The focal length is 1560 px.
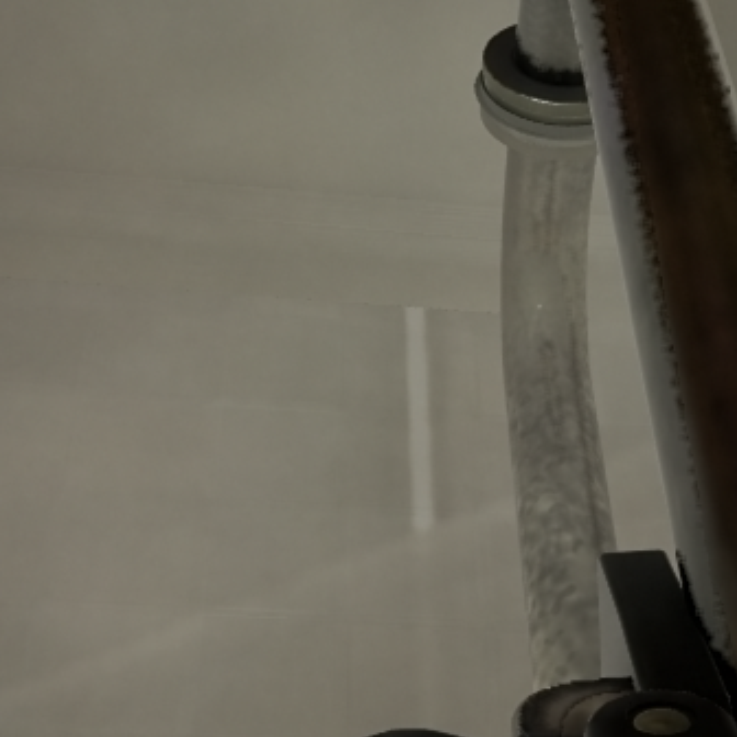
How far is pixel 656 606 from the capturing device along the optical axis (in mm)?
149

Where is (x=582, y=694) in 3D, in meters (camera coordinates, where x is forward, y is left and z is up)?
(0.138, -0.019, -0.029)

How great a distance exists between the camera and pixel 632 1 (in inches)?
8.29

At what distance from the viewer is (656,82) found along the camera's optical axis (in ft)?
0.641

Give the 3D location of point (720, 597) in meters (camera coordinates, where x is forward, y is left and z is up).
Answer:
(0.141, -0.032, -0.021)

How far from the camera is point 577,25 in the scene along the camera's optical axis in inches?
8.69

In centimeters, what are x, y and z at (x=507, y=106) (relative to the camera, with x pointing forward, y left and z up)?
(30.2, -2.7, 5.1)

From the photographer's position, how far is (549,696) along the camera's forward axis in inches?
5.42

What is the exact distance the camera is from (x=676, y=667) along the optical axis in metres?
0.136

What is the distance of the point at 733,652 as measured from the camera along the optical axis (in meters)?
0.138

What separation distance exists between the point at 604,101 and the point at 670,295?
42 millimetres

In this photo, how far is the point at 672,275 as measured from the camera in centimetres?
17.1

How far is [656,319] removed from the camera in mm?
169
